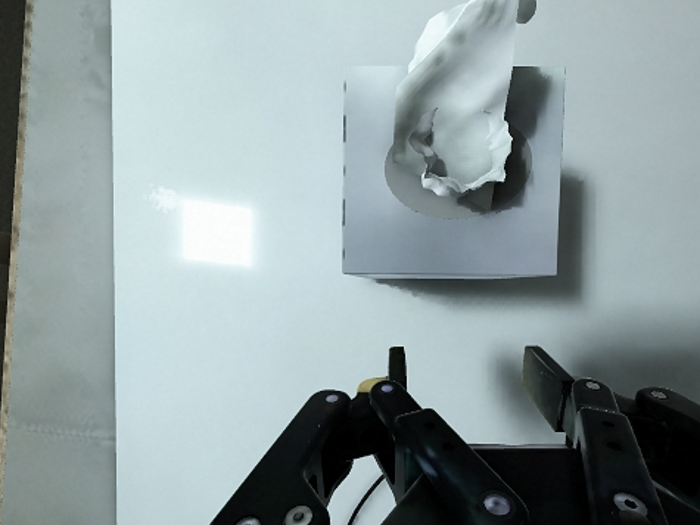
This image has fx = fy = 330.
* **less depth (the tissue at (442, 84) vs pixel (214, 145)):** The tissue at (442, 84).
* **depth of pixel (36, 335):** 34.7 centimetres.
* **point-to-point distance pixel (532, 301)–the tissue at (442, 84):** 21.8 centimetres.
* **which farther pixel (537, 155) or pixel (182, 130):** Pixel (182, 130).
